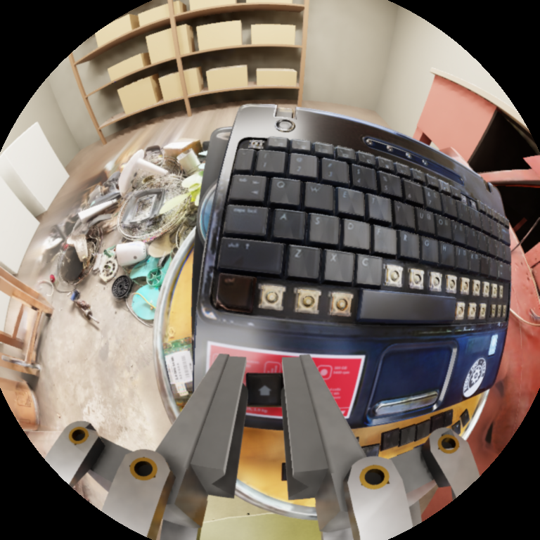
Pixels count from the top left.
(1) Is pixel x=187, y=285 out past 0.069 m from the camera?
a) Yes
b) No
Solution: a
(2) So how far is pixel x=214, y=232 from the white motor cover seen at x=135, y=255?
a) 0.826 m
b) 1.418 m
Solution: a
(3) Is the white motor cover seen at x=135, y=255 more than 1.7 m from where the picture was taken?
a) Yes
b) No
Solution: b
